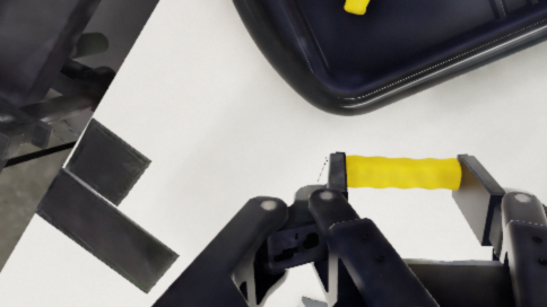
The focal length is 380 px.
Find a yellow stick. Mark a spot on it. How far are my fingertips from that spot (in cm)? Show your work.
Where the fingertips would meet: at (399, 170), depth ≈ 17.3 cm
Yellow stick: at (370, 175), depth ≈ 16.1 cm
Forward = object depth − fingertip depth = 16.1 − 17.3 = -1.2 cm
Right of the fingertips ≈ -1.4 cm
Down from the fingertips ≈ 0.1 cm
Straight-line distance = √(forward² + right² + down²) = √((-1.2)² + (-1.4)² + 0.1²) = 1.8 cm
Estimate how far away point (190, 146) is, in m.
0.262
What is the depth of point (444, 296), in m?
0.087
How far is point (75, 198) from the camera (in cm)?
28.5
